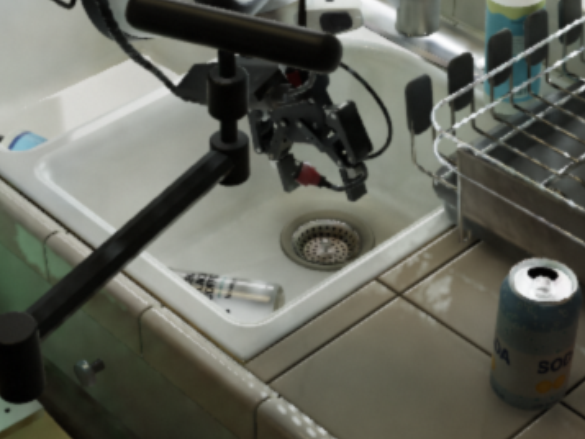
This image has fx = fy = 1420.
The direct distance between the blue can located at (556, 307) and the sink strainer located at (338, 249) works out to 0.59 m.
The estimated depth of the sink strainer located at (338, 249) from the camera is 1.69 m.
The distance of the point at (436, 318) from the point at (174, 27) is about 0.39 m.
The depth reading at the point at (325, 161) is 1.72 m.
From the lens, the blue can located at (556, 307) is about 1.12 m away.
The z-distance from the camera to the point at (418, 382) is 1.22 m.
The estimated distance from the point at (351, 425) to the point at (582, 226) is 0.26 m.
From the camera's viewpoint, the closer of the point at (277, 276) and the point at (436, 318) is the point at (436, 318).
